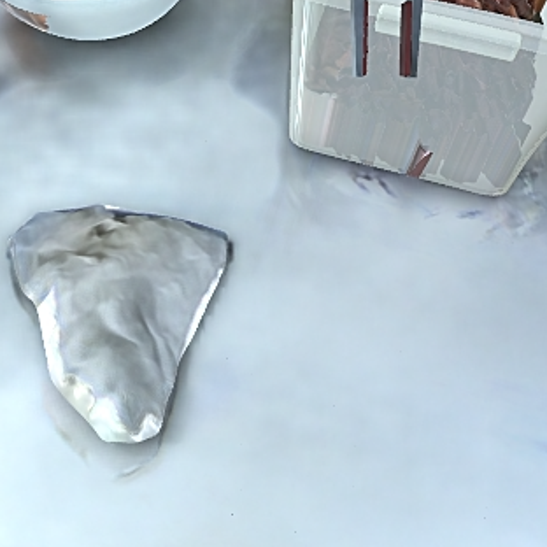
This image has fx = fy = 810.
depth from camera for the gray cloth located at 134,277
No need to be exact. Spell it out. fifty-seven centimetres
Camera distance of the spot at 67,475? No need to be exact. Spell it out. fifty-four centimetres
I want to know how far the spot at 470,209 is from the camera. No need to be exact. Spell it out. sixty-six centimetres
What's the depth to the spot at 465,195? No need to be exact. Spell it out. sixty-six centimetres
